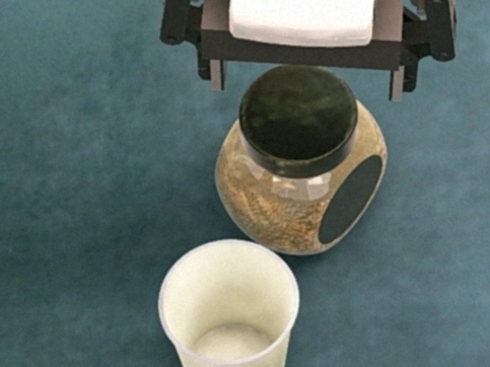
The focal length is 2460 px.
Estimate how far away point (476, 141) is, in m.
1.440
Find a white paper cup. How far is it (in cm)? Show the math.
Pixel: (250, 323)
Endpoints: (158, 303), (299, 303)
Size in pixels = 299 - 158 = 141 px
Physical size: about 7.4 cm
Distance from the camera = focal length * physical size / size in pixels = 2460 * 7.4 / 141 = 129.1 cm
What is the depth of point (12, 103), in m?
1.452
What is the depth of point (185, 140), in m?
1.439
